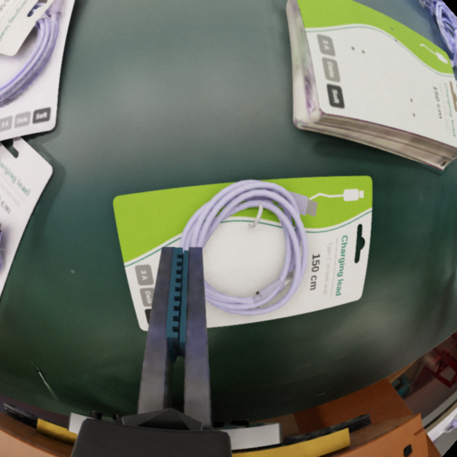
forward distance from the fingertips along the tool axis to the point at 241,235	1.3 in
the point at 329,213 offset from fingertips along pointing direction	1.6 in
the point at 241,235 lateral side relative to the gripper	right
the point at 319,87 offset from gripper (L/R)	right 2.8 in
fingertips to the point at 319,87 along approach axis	2.2 in
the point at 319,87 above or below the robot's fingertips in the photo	above
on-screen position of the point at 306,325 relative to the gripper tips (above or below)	below
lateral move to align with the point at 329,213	right 3.8 in
